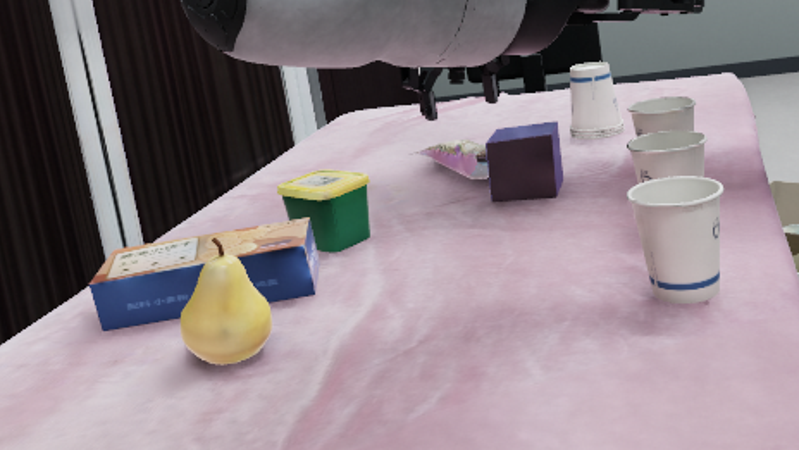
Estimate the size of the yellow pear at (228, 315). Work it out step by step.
Real span ≈ 7.3 cm
Edge pixels: (209, 361), (246, 274)
Span in pixels = √((246 − 209)² + (361 − 274)²) = 95 px
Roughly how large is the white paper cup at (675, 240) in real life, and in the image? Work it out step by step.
Real span ≈ 10.2 cm
Edge pixels: (675, 178), (675, 303)
Span in pixels = 303 − 178 = 125 px
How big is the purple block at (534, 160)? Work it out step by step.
Real span ≈ 8.3 cm
Edge pixels: (487, 166), (561, 158)
Span in pixels = √((561 − 487)² + (166 − 158)²) = 74 px
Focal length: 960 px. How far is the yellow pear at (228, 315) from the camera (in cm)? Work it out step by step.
Distance from the camera = focal length × real span ÷ span in pixels = 960 × 7.3 ÷ 95 = 73.8 cm
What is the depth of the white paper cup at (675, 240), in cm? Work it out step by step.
Distance from the camera = focal length × real span ÷ span in pixels = 960 × 10.2 ÷ 125 = 78.3 cm
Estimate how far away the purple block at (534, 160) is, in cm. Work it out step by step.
Distance from the camera = focal length × real span ÷ span in pixels = 960 × 8.3 ÷ 74 = 107.7 cm
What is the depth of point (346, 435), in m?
0.63
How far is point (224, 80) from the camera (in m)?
1.81
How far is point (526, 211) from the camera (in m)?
1.04
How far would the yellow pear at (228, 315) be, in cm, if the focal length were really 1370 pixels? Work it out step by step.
Distance from the camera = focal length × real span ÷ span in pixels = 1370 × 7.3 ÷ 95 = 105.3 cm
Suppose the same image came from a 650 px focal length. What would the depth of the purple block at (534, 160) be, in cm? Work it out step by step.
Distance from the camera = focal length × real span ÷ span in pixels = 650 × 8.3 ÷ 74 = 72.9 cm
